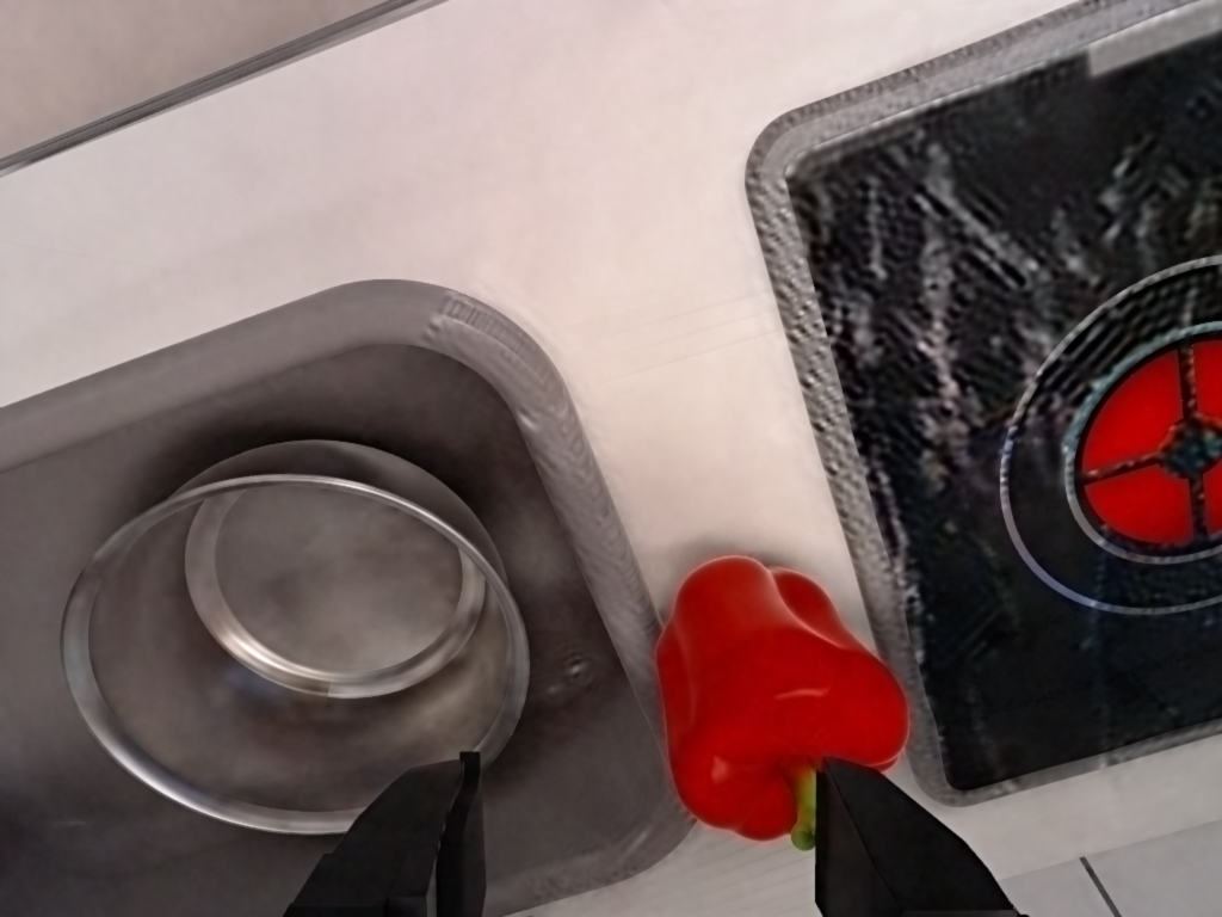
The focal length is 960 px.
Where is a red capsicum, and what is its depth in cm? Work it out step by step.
Location: (741, 761)
Opposite edges: (675, 786), (842, 621)
Size in the image = √((842 - 675)² + (786 - 621)²) = 235 px
True size ≈ 5.0 cm
Depth = focal length · true size / size in the image = 960 · 5.0 / 235 = 20.4 cm
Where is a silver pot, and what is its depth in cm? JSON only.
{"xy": [329, 640], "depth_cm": 30.4}
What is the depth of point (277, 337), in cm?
20.0
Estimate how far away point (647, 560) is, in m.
0.235
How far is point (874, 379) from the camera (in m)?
0.213
